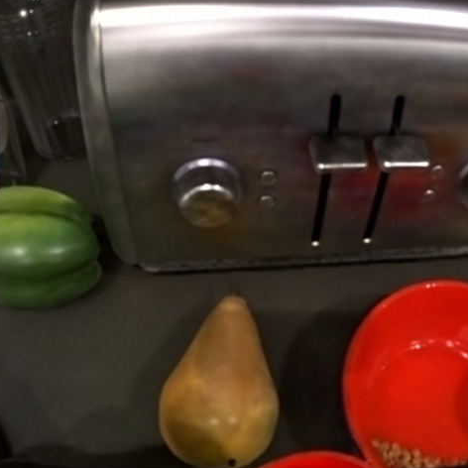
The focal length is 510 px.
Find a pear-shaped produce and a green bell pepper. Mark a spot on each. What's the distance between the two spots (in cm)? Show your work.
Pear-shaped produce: at (228, 429), depth ≈ 24.5 cm
Green bell pepper: at (38, 234), depth ≈ 29.4 cm
Offset across the image ≈ 15.1 cm
Depth offset = 29.4 − 24.5 = 4.9 cm
Total distance = √(offset across the image² + depth offset²) = √(15.1² + 4.9²) = 15.9 cm
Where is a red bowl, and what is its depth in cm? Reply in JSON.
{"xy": [424, 358], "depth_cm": 31.9}
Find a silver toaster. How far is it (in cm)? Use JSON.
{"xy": [341, 10], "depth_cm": 22.1}
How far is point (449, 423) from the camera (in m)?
0.292
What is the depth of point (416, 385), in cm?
30.8
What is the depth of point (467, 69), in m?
0.235
